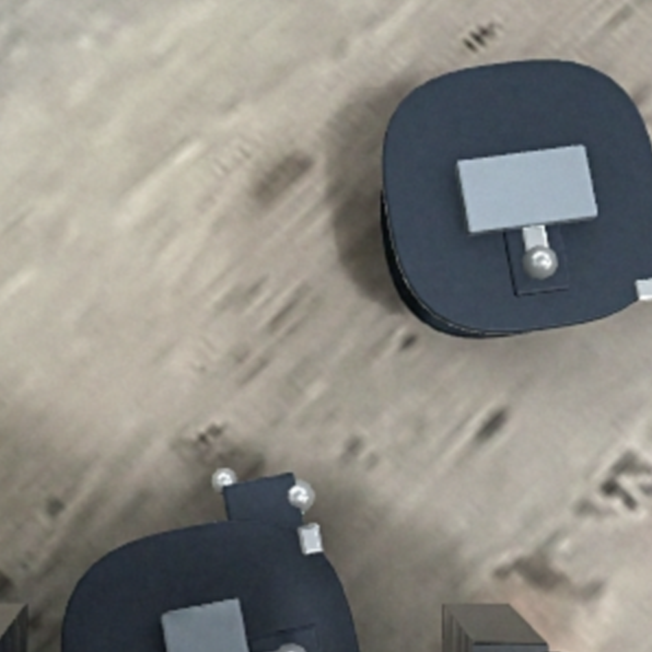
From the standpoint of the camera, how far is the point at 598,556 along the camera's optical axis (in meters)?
0.18

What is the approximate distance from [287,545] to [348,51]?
7.4 cm

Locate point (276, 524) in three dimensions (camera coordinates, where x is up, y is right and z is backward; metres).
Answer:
(-0.024, -0.006, -0.157)

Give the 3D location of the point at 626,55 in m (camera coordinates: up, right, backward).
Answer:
(0.040, 0.044, -0.192)

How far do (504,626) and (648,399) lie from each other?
0.171ft

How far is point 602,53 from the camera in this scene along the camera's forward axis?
19.2 centimetres

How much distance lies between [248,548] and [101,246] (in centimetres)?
5.1

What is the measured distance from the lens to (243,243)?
18.3cm

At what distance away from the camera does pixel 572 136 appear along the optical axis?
0.17 m

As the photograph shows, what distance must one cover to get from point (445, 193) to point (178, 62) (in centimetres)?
4.8

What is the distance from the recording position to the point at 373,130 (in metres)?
0.19

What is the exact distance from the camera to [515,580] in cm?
18.0

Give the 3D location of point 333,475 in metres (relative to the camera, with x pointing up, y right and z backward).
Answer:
(-0.021, 0.001, -0.180)

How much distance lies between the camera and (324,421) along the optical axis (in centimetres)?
18.1

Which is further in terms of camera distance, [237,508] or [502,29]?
[502,29]

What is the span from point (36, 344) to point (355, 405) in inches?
1.79

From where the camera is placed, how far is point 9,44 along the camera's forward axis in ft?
0.61

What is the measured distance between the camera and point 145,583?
155 millimetres
